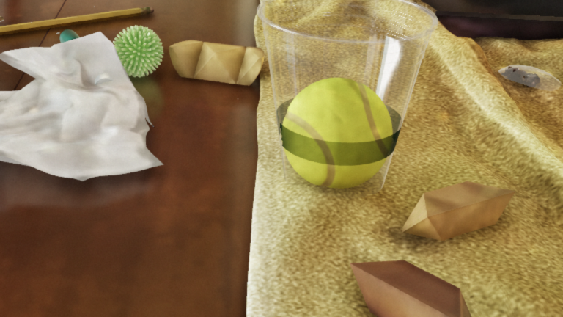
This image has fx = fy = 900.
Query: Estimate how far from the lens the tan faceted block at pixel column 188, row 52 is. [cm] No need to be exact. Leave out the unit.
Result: 70
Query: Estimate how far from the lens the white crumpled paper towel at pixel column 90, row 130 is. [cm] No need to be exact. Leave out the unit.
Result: 58
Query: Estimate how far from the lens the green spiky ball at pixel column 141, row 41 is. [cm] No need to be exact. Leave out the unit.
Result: 69
